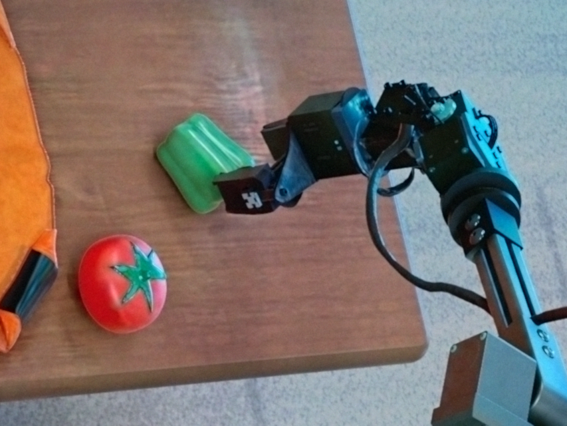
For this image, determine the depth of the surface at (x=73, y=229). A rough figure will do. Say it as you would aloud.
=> One hundred fifty-seven centimetres
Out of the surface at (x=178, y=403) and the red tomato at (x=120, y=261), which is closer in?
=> The red tomato at (x=120, y=261)
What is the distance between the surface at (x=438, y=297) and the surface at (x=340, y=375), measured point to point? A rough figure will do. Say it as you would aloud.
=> Nineteen centimetres
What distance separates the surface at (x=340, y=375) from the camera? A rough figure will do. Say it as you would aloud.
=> Two hundred seventy centimetres
